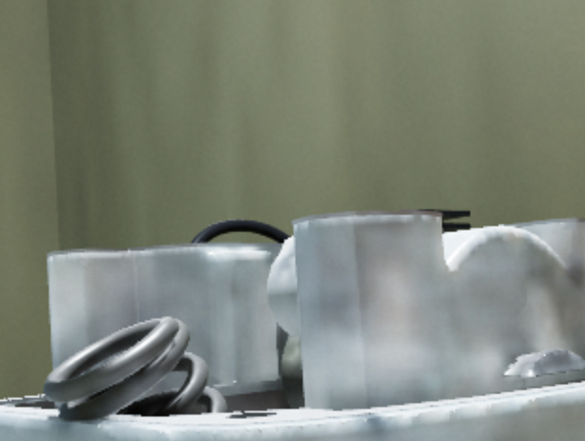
Q1. Is the black curved tube at (215,232) more than 70cm from where the picture was taken?
A. No B. Yes
A1. B

Q2. Estimate depth: the point at (158,336).
A. 14.1cm B. 23.8cm
A2. A

Q3. Find the depth of the dark valve spring at (155,362).
A. 6.4cm B. 14.0cm C. 3.0cm D. 1.4cm
A3. B

Q4. closer to camera: the point at (123,311) or the point at (469,323)?
A. the point at (123,311) B. the point at (469,323)
A4. B

Q5. Report the depth value at the point at (525,334).
A. 15.6cm B. 7.1cm C. 34.2cm D. 3.2cm
A5. A

Q6. Which is the closer of the two, the point at (252,287) or the point at (399,257)?
A. the point at (399,257) B. the point at (252,287)
A6. A

